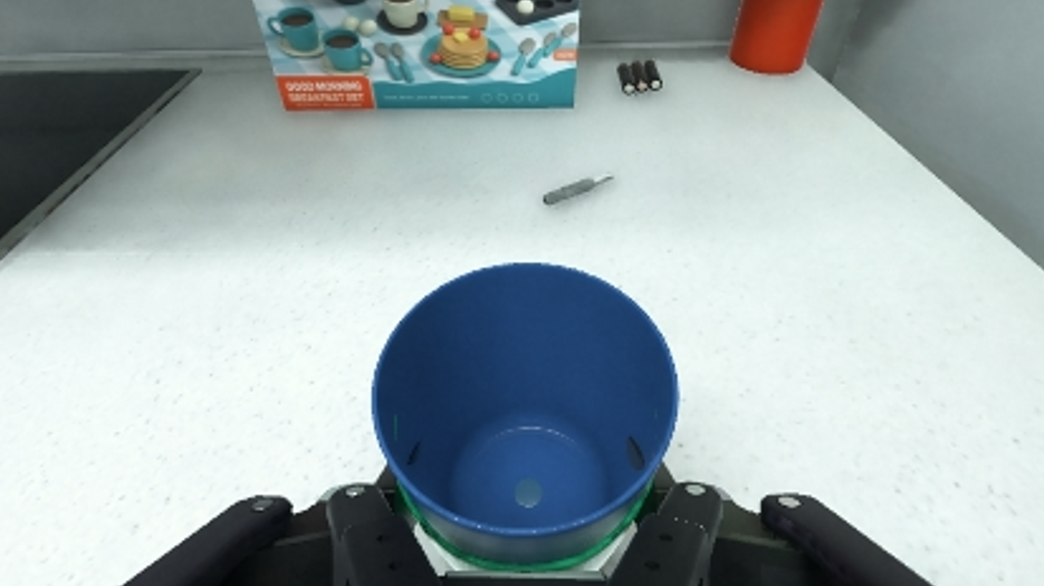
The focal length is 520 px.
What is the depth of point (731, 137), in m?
0.477
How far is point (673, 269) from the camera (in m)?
0.345
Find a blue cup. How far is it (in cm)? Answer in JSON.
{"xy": [489, 395], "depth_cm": 18.8}
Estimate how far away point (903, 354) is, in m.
0.293
